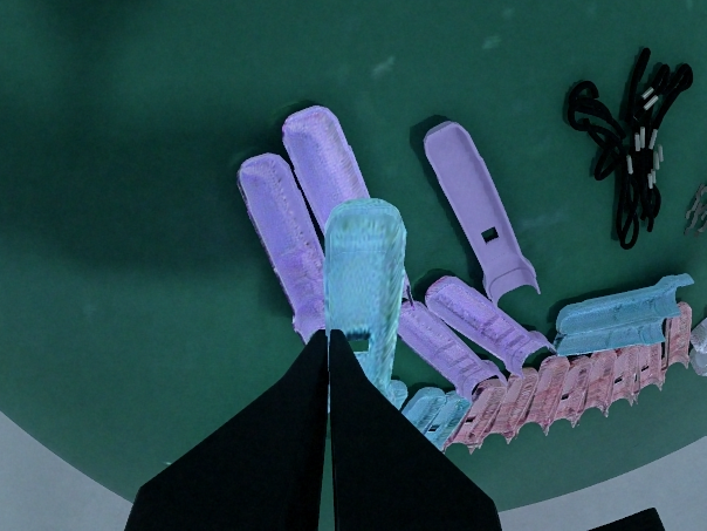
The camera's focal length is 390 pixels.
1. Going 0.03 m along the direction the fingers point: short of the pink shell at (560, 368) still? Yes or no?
Yes.
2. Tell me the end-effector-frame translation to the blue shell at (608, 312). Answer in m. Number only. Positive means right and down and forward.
0.151, 0.034, 0.055
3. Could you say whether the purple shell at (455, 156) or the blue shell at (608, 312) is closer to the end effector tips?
purple shell
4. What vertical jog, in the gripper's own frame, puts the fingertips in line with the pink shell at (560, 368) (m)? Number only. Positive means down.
0.082
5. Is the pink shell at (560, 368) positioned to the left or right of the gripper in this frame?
right
